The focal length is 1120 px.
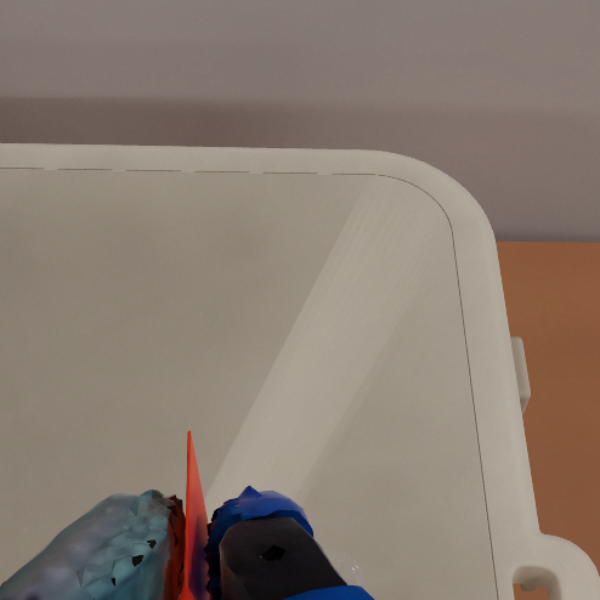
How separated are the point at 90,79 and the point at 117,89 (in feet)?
0.060

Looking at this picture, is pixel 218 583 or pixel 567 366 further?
pixel 567 366

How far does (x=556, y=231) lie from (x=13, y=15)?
426 mm

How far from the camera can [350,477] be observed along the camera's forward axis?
0.450 metres

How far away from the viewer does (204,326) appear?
49.4cm

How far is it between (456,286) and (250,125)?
0.977 feet

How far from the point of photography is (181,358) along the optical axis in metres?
0.482

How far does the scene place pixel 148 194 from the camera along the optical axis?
0.540 metres

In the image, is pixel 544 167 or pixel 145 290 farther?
pixel 544 167

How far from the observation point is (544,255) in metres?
0.832

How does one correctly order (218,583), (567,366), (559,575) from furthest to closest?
1. (567,366)
2. (559,575)
3. (218,583)

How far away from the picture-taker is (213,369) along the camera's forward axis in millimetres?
480

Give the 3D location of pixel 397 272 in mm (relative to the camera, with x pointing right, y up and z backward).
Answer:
(45, 12, -517)

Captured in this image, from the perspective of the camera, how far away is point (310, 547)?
9.2cm

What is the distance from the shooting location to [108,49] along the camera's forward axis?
28.14 inches

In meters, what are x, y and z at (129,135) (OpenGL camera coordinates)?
(-0.117, 0.112, -0.773)

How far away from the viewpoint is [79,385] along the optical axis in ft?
1.548

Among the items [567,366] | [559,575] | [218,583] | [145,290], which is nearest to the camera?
[218,583]

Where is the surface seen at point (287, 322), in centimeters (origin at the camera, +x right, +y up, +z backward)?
(-0.6, -1.0, -49.7)

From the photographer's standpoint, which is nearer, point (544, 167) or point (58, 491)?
point (58, 491)

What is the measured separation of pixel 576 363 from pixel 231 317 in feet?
1.162

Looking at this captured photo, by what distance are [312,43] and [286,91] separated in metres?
0.043

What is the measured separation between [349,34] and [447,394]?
1.029ft
